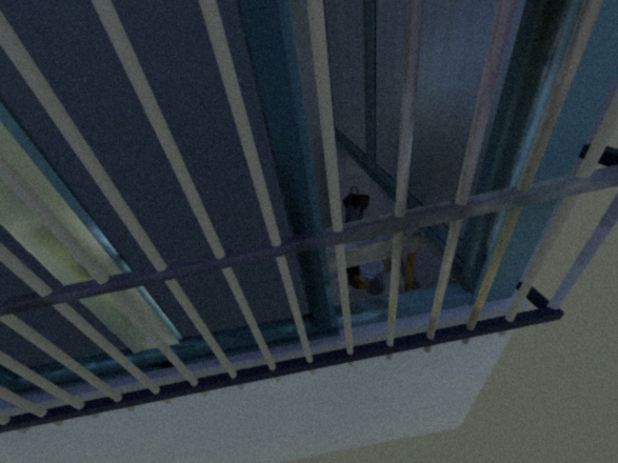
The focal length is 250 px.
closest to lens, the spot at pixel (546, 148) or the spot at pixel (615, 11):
the spot at pixel (615, 11)
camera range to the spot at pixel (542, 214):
658 mm
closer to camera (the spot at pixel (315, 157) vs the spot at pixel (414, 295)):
the spot at pixel (414, 295)
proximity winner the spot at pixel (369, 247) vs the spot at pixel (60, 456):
the spot at pixel (369, 247)
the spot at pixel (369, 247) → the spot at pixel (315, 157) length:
1854 mm
